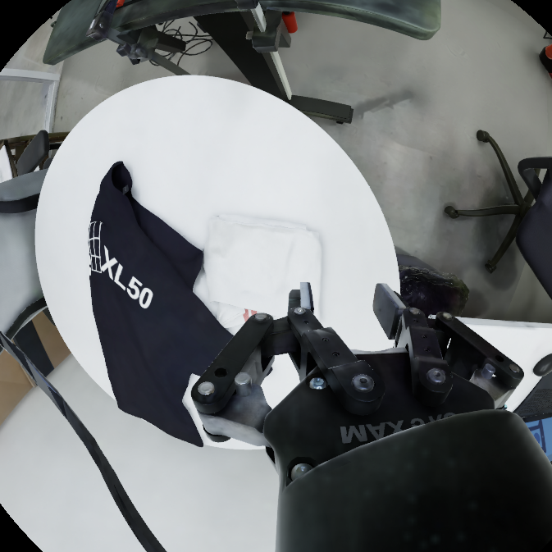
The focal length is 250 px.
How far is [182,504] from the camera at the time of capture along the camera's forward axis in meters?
0.573

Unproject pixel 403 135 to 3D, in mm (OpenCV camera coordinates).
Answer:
(529, -608, 853)

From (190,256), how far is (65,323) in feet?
1.739

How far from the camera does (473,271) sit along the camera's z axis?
100.7cm

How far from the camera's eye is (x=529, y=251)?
1.544 ft

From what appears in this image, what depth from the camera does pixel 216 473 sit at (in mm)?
721

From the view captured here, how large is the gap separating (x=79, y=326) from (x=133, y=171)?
0.458 meters

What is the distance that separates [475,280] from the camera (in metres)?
1.020

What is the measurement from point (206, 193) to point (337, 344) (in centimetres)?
32.4

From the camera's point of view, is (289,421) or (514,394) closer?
(289,421)

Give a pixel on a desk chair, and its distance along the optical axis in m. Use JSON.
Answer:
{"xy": [548, 247], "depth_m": 0.445}

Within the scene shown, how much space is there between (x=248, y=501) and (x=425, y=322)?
947 millimetres

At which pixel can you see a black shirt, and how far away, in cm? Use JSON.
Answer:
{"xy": [161, 315], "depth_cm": 43.4}

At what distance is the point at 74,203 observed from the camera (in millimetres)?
386

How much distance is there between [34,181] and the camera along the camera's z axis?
0.421m

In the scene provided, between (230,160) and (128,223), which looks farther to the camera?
(128,223)

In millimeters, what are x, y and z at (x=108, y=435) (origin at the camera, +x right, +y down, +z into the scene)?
(-756, 687, 768)

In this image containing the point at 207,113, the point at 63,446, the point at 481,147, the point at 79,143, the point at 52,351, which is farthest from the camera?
the point at 52,351

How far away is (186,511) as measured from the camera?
552mm
